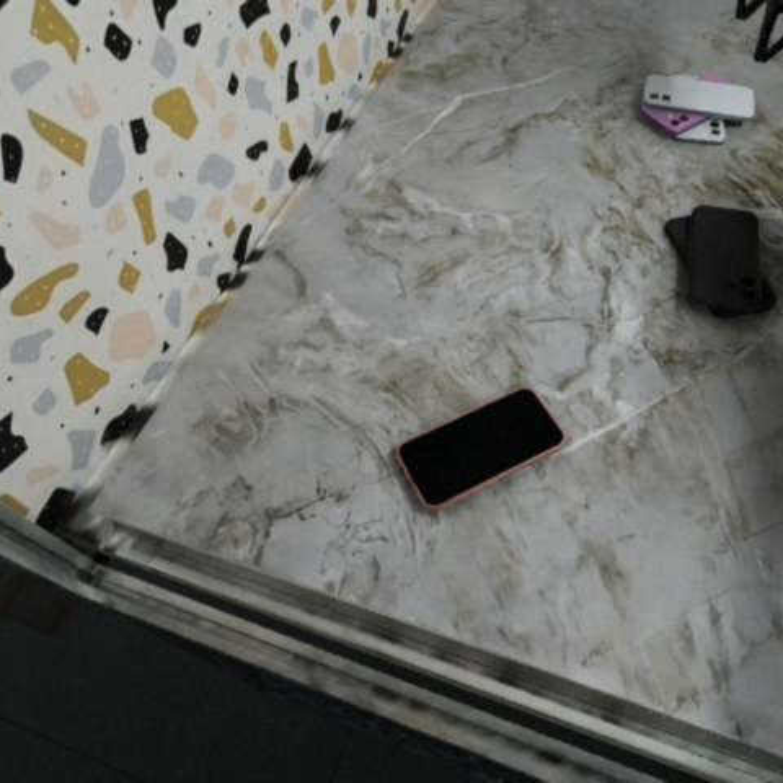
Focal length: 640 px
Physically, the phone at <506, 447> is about 6 in in length.
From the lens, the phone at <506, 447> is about 23 in away.
